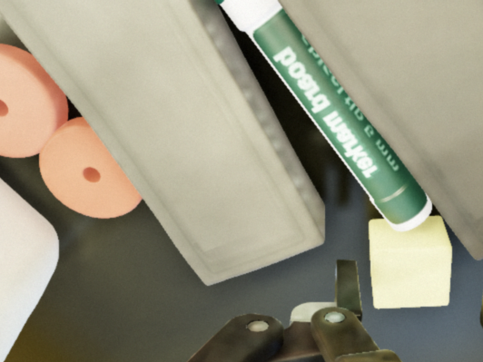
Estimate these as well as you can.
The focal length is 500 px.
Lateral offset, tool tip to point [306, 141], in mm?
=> Left: 39 mm
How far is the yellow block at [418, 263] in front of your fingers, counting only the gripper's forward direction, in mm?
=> 8 mm
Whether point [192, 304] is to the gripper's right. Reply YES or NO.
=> NO
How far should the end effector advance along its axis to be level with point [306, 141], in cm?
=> 2.1 cm
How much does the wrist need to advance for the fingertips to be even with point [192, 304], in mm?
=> 40 mm
